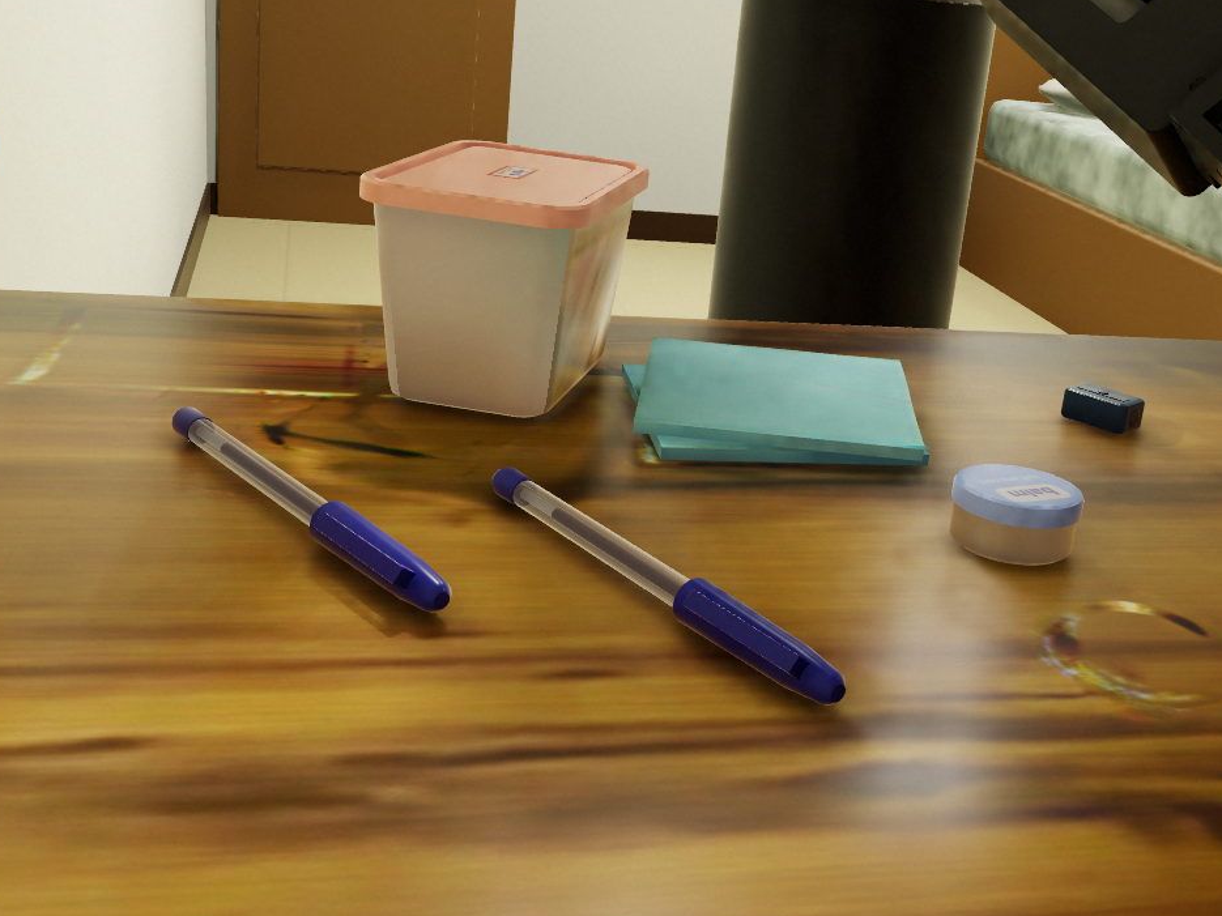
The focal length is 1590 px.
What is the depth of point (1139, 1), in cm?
48.8
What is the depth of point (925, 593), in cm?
42.6
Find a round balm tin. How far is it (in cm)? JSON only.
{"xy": [961, 528], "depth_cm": 45.9}
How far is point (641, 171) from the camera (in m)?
0.574
